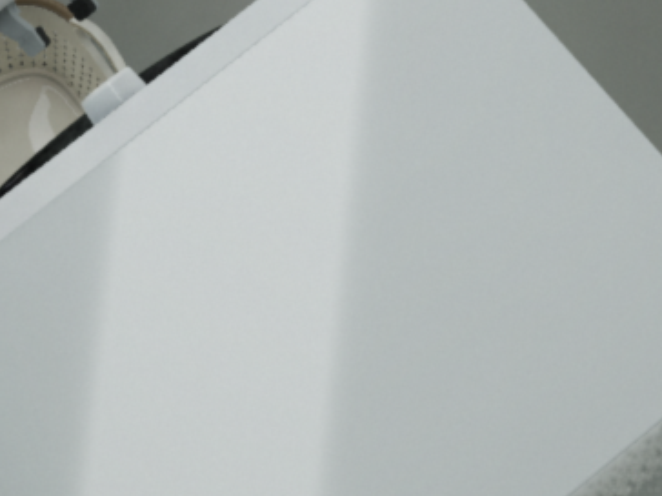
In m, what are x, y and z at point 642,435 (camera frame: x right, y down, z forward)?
(0.246, 0.148, 4.152)

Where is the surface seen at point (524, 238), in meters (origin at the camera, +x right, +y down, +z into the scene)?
(0.155, -0.007, 4.200)

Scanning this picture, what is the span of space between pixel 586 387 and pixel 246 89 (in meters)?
0.37

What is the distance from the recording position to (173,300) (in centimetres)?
418.3

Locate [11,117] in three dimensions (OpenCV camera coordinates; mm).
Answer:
(-310, -127, 5125)

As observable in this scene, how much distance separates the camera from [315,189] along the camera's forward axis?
13.819 ft

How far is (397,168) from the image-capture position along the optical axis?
13.838 ft

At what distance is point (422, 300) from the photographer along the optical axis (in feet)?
13.73

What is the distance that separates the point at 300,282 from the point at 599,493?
36.9cm

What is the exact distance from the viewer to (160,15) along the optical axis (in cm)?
516.9

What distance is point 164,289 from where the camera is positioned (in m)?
4.19

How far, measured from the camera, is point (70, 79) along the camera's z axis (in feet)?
16.79

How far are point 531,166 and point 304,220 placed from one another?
0.617 feet

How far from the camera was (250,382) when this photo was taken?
4.16 metres

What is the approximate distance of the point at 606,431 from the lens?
415.1 cm
